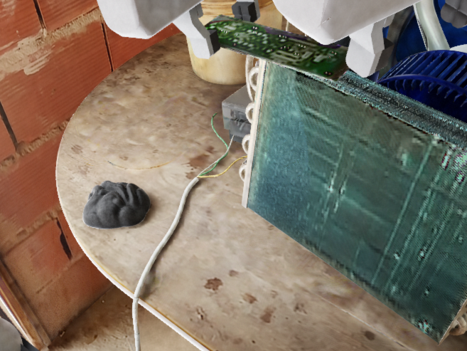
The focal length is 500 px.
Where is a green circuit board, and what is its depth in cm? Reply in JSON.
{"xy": [334, 64], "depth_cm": 36.4}
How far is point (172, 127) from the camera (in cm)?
90.8
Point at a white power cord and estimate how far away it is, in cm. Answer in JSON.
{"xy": [178, 213], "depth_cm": 74.9}
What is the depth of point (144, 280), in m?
0.674
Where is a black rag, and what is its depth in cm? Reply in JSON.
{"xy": [126, 204], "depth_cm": 75.3}
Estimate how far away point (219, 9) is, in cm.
86.3
